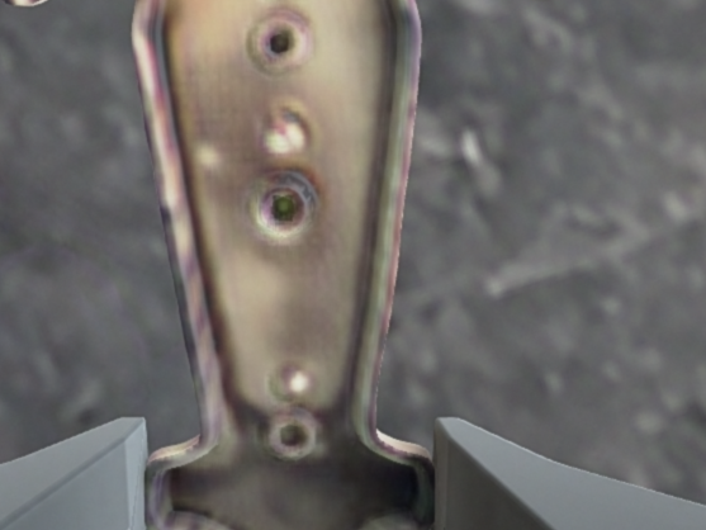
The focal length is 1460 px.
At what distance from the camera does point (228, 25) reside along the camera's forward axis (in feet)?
0.497

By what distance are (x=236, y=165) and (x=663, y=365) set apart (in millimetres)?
99

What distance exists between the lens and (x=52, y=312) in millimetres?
224

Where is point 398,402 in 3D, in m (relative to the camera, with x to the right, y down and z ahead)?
(0.007, 0.021, 0.227)

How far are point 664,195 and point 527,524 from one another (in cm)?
13.0

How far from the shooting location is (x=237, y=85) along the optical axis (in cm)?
15.2

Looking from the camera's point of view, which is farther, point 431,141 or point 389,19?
point 431,141

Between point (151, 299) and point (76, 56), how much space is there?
3.9 centimetres

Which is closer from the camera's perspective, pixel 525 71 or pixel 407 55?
pixel 407 55

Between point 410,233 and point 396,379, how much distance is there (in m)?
0.023

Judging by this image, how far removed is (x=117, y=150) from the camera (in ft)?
0.725

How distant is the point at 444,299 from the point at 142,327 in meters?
0.047

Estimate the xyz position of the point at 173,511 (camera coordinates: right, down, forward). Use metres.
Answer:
(-0.020, 0.027, 0.161)

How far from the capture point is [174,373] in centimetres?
22.6

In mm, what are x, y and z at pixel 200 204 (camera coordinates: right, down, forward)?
(-16, -6, 154)

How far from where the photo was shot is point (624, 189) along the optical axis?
0.224 meters

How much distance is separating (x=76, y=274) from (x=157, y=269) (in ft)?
0.041

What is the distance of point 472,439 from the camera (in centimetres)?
13.9

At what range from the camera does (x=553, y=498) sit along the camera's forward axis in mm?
107

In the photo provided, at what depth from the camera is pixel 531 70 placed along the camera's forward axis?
0.726 ft

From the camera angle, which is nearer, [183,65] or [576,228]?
[183,65]
